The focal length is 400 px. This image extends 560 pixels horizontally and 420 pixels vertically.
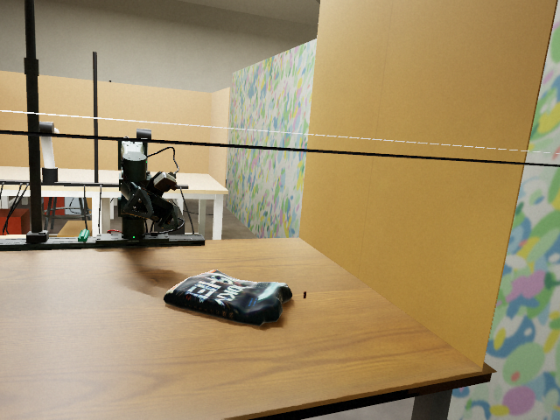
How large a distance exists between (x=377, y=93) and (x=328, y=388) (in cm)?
68.8

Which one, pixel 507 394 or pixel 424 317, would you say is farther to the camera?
pixel 507 394

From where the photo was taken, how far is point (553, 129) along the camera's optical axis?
4.022 feet

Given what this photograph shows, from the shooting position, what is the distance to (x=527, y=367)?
1305 mm

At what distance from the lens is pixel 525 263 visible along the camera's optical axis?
1.312 meters

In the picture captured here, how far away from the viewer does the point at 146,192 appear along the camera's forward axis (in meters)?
0.958

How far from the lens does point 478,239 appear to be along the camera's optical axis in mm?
688

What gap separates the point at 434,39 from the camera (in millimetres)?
791

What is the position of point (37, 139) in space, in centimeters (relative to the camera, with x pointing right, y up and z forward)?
(-64.0, 18.6, 105.5)

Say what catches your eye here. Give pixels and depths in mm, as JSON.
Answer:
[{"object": "folded black shirt", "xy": [254, 300], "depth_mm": 812}]

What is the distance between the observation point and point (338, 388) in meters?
0.600

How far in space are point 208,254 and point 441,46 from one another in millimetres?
785

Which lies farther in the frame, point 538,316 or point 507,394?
point 507,394

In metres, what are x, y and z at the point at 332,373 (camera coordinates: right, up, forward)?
(0.083, -0.260, 0.636)

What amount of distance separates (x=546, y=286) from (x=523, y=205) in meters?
0.266

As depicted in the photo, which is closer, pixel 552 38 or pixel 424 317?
pixel 424 317

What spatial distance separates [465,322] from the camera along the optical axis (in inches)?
28.07

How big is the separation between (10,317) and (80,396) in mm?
296
